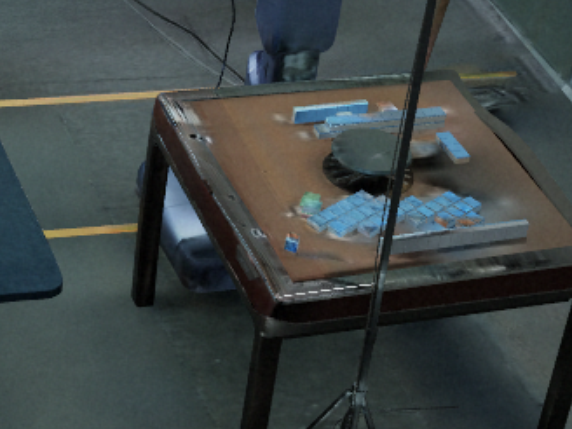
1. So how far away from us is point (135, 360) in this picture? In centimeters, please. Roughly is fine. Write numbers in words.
Five hundred sixteen centimetres.
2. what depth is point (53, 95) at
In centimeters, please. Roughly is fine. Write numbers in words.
Six hundred thirty-four centimetres.
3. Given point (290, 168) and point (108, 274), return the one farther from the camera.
Point (108, 274).
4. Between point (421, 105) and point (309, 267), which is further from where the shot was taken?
Point (421, 105).
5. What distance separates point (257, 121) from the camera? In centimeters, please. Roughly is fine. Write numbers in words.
Four hundred ninety-four centimetres.
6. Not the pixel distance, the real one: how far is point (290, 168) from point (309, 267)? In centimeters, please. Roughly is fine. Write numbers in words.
Forty-six centimetres.
